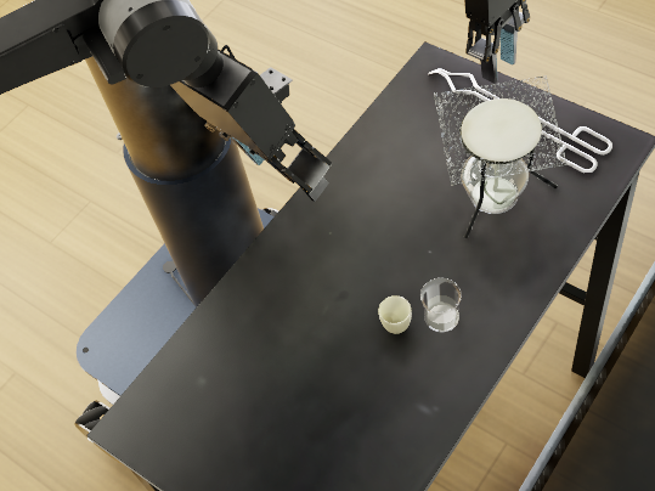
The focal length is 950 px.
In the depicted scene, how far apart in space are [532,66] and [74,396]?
1.410 m

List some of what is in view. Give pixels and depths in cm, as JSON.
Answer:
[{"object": "cream ceramic crucible", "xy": [391, 312], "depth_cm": 125.6}, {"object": "wire gauze", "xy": [504, 131], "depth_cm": 123.2}, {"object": "clear glass beaker", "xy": [435, 303], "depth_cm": 124.5}]

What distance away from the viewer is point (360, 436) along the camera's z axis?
117.8 cm

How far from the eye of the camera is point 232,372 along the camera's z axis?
4.104 ft

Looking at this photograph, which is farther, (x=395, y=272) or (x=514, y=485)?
(x=514, y=485)

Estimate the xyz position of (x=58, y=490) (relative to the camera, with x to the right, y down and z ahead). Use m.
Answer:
(-0.563, 0.513, 1.991)

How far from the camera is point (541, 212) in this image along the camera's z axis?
1.330 metres

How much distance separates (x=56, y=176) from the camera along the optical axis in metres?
2.478

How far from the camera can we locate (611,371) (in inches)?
77.98

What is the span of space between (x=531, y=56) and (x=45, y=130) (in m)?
1.312

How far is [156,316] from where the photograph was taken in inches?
73.56

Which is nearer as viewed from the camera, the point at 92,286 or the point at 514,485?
the point at 514,485

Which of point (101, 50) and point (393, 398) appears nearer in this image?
point (101, 50)

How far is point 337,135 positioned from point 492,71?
1.082 m

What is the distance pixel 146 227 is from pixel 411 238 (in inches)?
45.74

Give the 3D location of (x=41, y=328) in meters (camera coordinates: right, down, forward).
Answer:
(-0.665, 0.194, 2.222)

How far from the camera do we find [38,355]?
2.183 m

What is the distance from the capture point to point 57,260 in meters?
2.327
